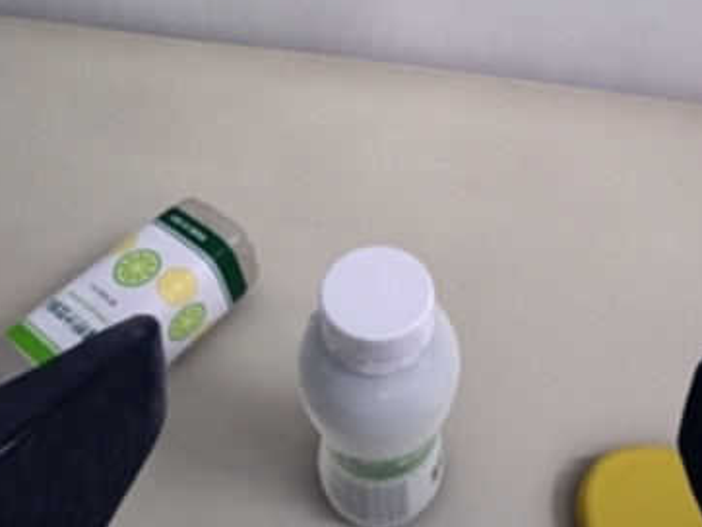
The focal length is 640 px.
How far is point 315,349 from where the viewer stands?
236mm

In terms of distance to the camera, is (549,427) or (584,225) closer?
(549,427)

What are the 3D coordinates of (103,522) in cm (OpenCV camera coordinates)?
(-3.8, 4.1, 11.0)

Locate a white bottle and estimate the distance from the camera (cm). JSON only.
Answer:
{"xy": [375, 489], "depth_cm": 29.4}

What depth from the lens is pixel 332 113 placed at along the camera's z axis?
1.740ft

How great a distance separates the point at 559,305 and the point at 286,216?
0.660ft

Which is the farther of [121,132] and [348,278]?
[121,132]

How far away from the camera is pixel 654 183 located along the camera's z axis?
0.467 m

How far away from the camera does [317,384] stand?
23.4cm

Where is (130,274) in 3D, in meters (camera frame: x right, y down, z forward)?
(-0.118, 0.004, 0.368)

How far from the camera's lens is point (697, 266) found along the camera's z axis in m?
0.419

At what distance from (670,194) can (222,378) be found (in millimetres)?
346

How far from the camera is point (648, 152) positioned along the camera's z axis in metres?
0.487

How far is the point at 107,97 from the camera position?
1.812 ft

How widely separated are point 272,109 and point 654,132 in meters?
0.321

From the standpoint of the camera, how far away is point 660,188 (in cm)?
46.3

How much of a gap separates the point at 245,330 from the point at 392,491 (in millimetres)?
155

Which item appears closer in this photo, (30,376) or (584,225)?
(30,376)
